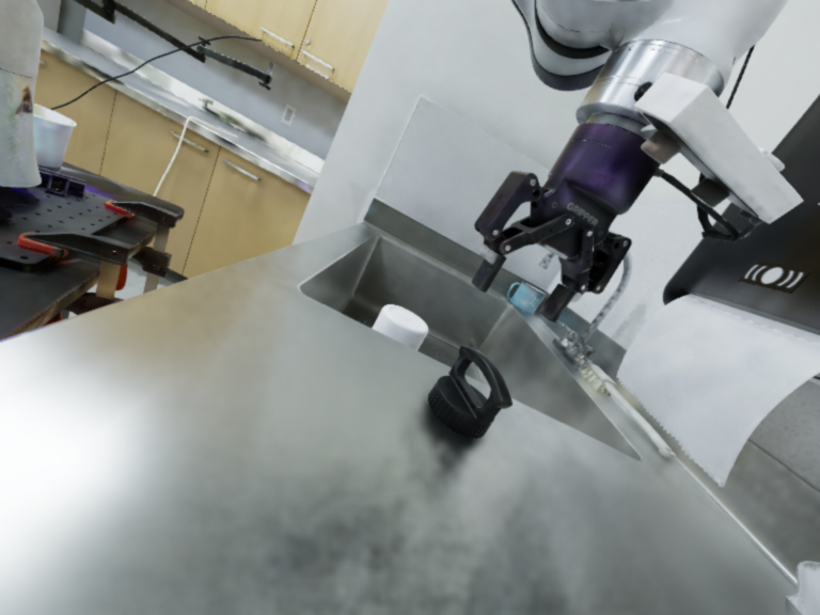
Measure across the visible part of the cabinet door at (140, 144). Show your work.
True span ≈ 30.5 cm
Edges: (109, 132), (172, 157)
Span in the image = √((172 - 109)² + (157 - 132)²) = 68 px
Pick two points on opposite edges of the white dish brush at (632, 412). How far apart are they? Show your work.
True span ≈ 25.0 cm
Edges: (587, 368), (675, 455)
Span in the image = √((675 - 587)² + (455 - 368)²) = 124 px
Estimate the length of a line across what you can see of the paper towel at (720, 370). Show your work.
True span ≈ 18.3 cm
Edges: (654, 314), (769, 411)
Span in the image = √((769 - 654)² + (411 - 314)²) = 150 px
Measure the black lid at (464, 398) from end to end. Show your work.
True span ≈ 7.4 cm
Edges: (442, 422), (495, 366)
Span in the image = √((495 - 442)² + (422 - 366)²) = 77 px
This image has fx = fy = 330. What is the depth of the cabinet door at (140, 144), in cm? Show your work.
Depth = focal length × true span / span in the image = 330 × 30.5 / 68 = 148.0 cm
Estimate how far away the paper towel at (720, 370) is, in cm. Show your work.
Depth = focal length × true span / span in the image = 330 × 18.3 / 150 = 40.3 cm
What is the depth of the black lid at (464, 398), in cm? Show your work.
Depth = focal length × true span / span in the image = 330 × 7.4 / 77 = 31.7 cm
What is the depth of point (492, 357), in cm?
113.6
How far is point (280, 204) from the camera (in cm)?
150.8
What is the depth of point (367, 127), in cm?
113.9
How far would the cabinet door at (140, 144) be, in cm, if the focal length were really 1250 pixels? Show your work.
Depth = focal length × true span / span in the image = 1250 × 30.5 / 68 = 560.7 cm
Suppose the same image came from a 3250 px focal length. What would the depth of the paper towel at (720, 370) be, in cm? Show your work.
Depth = focal length × true span / span in the image = 3250 × 18.3 / 150 = 396.5 cm
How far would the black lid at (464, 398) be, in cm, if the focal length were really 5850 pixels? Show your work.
Depth = focal length × true span / span in the image = 5850 × 7.4 / 77 = 562.2 cm
